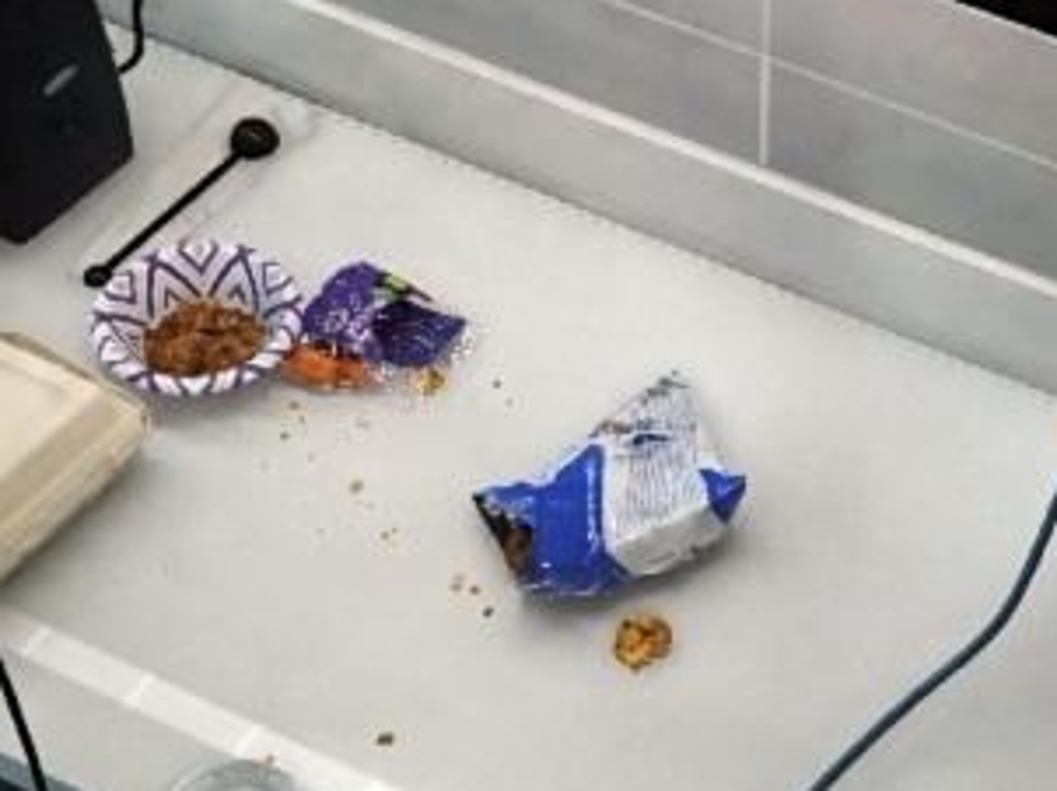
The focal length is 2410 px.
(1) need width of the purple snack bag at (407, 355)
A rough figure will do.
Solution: roughly 0.1 metres
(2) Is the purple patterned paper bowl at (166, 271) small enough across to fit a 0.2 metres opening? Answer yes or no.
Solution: yes
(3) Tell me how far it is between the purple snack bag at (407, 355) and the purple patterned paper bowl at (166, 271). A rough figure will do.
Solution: roughly 0.2 metres
